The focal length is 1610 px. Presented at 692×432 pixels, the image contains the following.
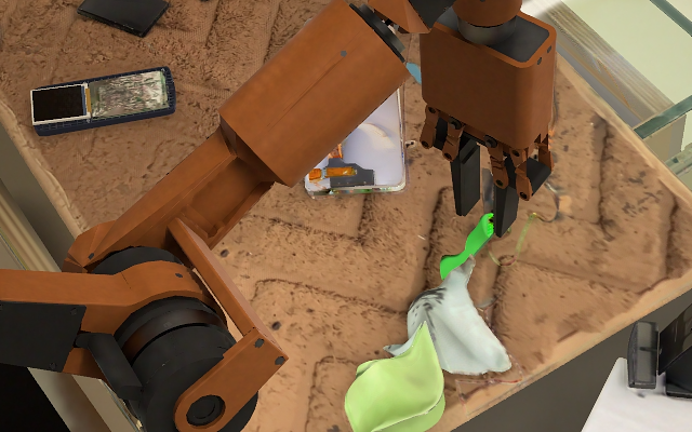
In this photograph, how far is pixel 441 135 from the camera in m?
1.108

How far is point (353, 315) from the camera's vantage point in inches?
45.05

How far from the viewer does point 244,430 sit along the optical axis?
1.095 metres

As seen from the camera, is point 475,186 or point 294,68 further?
point 475,186

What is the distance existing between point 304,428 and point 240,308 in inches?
12.57

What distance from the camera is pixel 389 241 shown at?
1.180 metres

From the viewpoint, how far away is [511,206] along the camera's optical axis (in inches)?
44.52

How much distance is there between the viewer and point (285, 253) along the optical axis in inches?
46.47

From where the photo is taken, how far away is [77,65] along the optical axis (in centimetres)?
130.4

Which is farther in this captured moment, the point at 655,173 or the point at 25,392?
the point at 25,392

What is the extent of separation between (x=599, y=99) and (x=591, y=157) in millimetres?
58

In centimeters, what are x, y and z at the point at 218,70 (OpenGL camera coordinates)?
(-10.2, 11.7, -129.1)

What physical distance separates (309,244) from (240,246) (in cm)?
5.1

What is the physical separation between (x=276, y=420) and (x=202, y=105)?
0.293 metres

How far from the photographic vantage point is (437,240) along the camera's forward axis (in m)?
1.178

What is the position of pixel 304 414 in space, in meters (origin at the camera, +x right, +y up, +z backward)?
(-0.028, -0.136, -1.100)

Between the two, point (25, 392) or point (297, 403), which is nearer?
point (297, 403)

